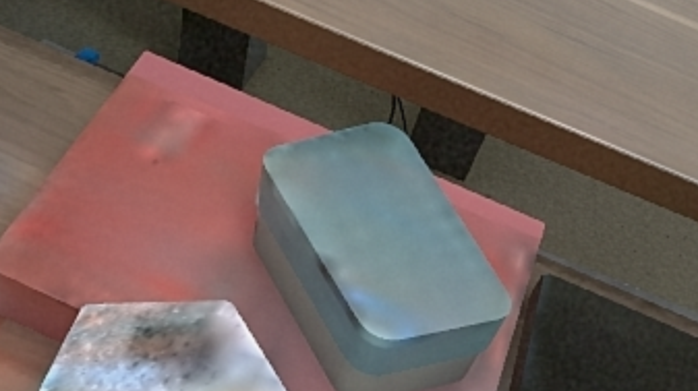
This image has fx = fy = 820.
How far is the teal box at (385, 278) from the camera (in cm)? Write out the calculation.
Real size ~ 12.4 cm
Endpoints: (306, 138), (445, 384)
Size in the image = sqrt((445 - 306)**2 + (384 - 138)**2) = 283 px
Depth = focal length * real size / size in the image = 820 * 12.4 / 283 = 35.9 cm
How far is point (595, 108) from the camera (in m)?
0.471
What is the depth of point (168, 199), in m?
0.388
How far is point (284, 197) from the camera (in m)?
0.340
